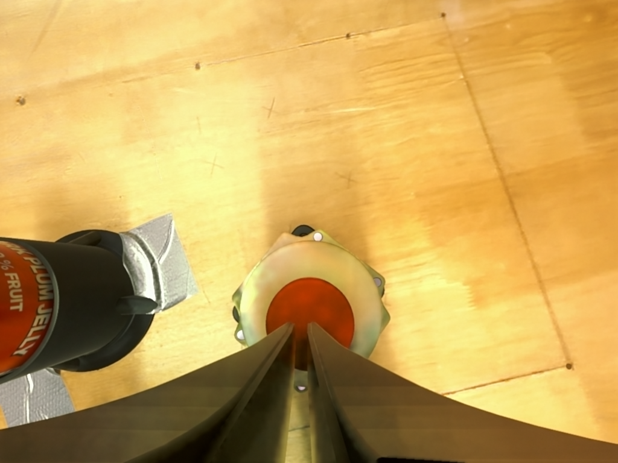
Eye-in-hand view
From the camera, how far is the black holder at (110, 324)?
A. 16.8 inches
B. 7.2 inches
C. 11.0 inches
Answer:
B. 7.2 inches
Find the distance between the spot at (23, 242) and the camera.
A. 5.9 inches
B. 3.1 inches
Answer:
A. 5.9 inches
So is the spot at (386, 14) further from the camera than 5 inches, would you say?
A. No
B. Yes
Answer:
B. Yes
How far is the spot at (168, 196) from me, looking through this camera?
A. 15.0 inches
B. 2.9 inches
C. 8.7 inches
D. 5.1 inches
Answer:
C. 8.7 inches
